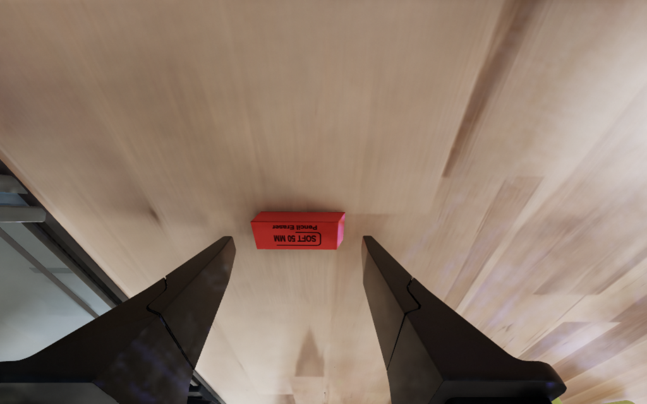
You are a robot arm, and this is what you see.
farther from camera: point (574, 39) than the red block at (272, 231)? nope
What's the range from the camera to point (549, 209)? Roughly 13.1 centimetres.
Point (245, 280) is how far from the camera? 17.2 centimetres from the camera.
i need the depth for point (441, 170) 11.5 centimetres.
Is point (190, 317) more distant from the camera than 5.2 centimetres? yep
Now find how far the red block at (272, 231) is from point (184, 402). My estimate is 7.0 centimetres.
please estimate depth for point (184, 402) Depth: 9.5 centimetres.
